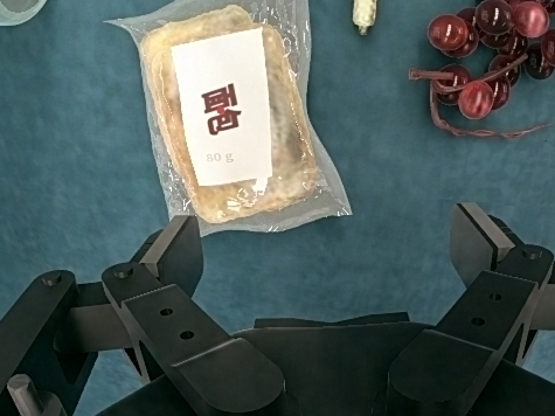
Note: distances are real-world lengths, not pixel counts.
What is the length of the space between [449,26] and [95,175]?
0.771 ft

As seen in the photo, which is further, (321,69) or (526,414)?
(321,69)

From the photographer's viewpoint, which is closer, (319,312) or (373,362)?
(373,362)

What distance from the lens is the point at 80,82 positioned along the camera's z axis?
0.258 m

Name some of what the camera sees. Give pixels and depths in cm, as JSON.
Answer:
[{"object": "bread", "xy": [209, 118], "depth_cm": 20.9}, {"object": "grapes", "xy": [510, 44], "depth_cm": 21.2}]

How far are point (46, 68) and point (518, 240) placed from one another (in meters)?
0.283

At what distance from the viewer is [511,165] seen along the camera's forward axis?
25.5cm

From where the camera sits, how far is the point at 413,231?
276mm

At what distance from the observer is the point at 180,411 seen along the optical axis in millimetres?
65

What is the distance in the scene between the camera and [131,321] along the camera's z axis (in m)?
0.084

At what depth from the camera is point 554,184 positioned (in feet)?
0.844

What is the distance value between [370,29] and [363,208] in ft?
0.358

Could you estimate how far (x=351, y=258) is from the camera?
28.6cm

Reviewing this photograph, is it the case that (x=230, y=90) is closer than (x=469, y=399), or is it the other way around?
(x=469, y=399)

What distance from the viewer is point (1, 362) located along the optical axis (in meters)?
0.072

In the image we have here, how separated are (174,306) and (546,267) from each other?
82mm

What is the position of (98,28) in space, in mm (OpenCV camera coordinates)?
(-114, -108, 246)

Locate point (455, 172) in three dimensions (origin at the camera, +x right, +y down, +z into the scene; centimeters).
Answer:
(11.0, -2.0, 26.0)
